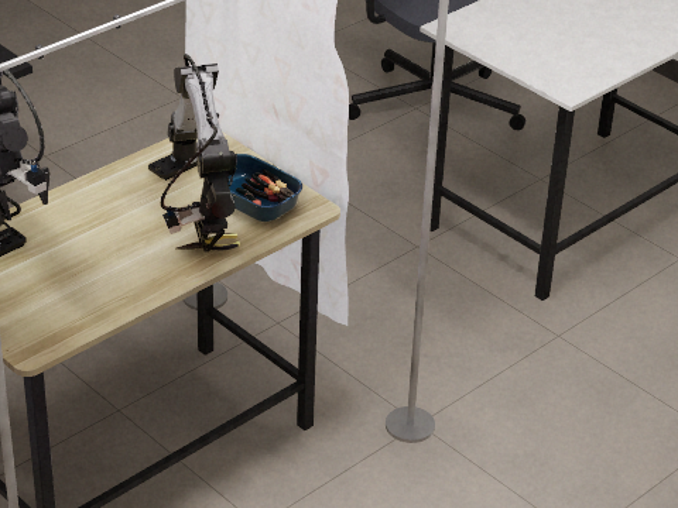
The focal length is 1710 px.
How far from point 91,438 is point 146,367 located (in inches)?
13.00

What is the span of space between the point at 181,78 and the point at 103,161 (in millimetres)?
1803

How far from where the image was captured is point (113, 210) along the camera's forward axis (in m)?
4.315

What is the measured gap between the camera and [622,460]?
186.03 inches

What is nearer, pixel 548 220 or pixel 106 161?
pixel 548 220

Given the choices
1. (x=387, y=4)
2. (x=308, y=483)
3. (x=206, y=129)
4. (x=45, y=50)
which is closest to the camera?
(x=45, y=50)

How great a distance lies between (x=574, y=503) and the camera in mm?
4585

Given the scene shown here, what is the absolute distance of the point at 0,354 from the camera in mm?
3502

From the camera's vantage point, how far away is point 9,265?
411.6 cm

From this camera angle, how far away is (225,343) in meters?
5.075

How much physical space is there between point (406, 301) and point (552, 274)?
497 mm

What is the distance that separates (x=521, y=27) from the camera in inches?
203.10

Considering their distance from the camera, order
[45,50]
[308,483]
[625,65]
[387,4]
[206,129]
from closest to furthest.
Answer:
[45,50] < [206,129] < [308,483] < [625,65] < [387,4]

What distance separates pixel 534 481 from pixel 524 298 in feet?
2.673

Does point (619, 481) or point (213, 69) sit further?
point (619, 481)

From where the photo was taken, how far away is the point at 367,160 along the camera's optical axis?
589.8 centimetres

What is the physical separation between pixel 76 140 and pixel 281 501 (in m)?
1.896

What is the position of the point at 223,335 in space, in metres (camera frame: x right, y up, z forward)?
(-0.344, -0.243, 5.106)

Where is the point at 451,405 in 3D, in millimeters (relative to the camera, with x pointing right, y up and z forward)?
(321, -435, 4885)

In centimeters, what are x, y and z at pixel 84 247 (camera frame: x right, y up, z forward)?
(-62.4, 1.6, 418.6)

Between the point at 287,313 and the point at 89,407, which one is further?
the point at 287,313

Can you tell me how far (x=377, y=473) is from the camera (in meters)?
4.652

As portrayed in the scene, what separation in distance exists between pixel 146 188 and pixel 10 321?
2.018 ft
